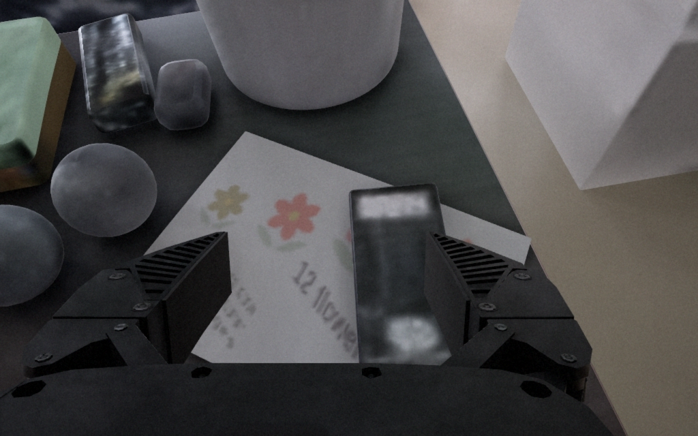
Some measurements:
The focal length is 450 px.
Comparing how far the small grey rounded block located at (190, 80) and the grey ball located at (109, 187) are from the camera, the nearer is the grey ball.
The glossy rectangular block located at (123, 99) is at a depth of 32.6 cm.
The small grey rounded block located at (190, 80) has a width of 3.9 cm.
